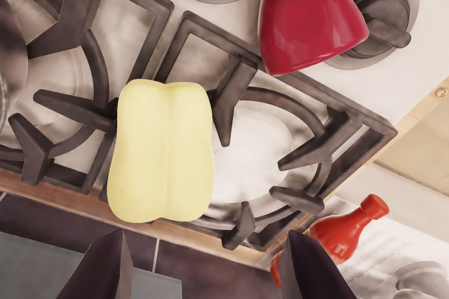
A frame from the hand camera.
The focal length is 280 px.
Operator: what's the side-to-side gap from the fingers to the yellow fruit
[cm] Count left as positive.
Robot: 1.2
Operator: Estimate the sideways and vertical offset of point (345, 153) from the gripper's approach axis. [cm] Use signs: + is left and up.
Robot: (-8.8, -2.0)
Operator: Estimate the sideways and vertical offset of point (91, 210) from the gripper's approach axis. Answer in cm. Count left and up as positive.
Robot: (9.4, -9.1)
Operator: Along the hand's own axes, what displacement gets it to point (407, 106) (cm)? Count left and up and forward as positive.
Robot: (-11.5, 1.3, 7.9)
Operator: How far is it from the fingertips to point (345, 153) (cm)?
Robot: 12.0
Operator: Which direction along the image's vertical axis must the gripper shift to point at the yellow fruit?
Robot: up
